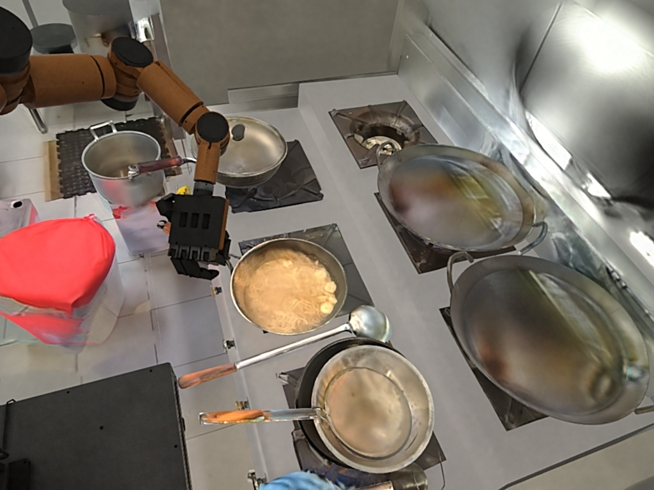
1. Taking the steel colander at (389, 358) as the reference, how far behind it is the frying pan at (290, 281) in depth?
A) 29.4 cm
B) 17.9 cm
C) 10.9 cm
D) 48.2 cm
B) 17.9 cm
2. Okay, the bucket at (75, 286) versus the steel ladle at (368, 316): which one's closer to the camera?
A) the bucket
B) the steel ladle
B) the steel ladle
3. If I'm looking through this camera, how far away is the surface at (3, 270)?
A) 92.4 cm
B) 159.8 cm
B) 159.8 cm
